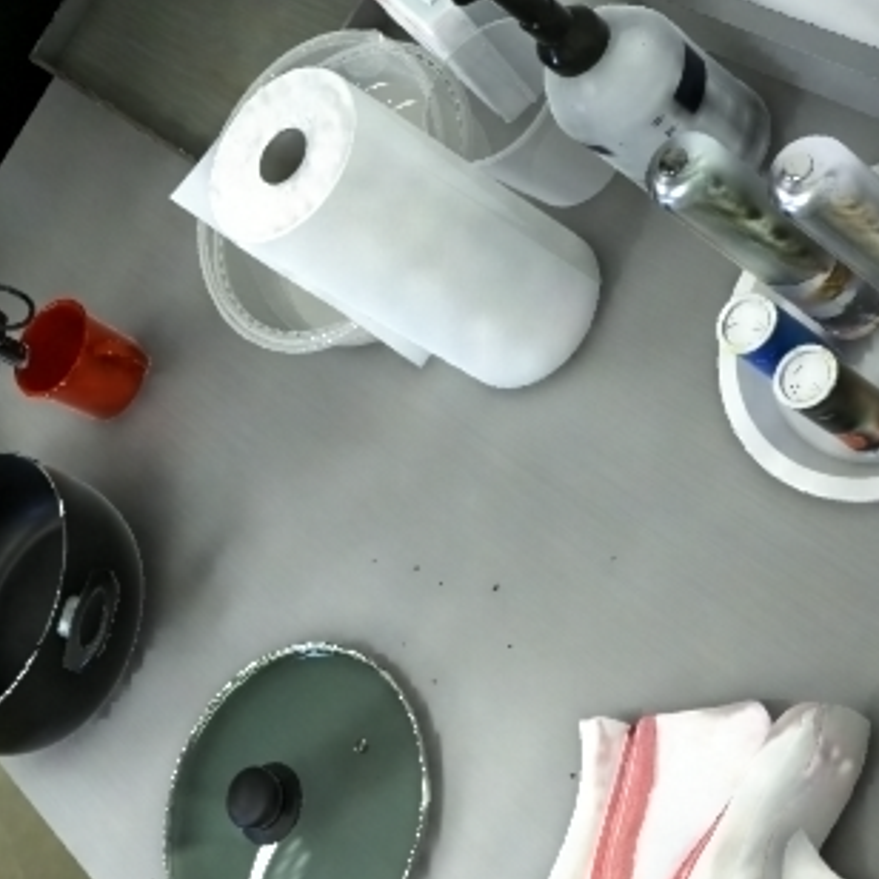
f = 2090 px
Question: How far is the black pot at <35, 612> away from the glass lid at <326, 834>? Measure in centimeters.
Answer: 43

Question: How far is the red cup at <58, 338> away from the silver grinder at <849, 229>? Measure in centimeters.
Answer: 84

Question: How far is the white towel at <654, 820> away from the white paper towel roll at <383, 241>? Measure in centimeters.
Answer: 40

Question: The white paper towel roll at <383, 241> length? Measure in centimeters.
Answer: 30

